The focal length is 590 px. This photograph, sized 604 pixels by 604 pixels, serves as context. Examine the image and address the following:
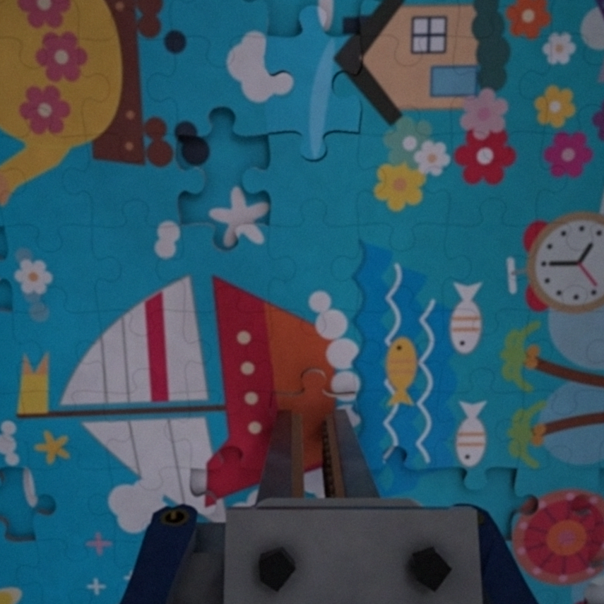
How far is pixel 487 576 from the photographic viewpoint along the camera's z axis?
11.0 cm

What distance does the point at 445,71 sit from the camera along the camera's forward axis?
169mm

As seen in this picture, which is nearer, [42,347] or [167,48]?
[167,48]

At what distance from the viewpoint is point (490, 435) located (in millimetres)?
199

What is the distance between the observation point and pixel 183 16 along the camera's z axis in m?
0.164

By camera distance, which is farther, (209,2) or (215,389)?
(215,389)

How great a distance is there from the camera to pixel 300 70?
168 millimetres

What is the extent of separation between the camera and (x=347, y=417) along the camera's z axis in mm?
181

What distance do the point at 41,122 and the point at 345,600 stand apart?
6.29 inches

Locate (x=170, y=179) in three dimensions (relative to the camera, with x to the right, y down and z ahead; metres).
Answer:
(-0.040, -0.037, 0.176)

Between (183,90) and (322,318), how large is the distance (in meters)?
0.081

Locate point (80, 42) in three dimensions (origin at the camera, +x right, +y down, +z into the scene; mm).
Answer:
(-64, -75, 166)

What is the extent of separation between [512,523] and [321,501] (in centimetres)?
15.3

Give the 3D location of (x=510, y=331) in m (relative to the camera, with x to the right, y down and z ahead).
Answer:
(0.066, 0.009, 0.190)

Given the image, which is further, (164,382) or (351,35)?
(164,382)

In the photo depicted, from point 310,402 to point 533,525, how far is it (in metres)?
0.089

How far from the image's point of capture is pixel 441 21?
0.543 ft

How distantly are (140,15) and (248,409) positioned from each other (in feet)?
0.410

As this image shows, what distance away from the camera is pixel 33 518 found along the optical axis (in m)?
0.205

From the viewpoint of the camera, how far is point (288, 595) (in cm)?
6.4

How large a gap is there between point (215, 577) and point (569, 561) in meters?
0.145
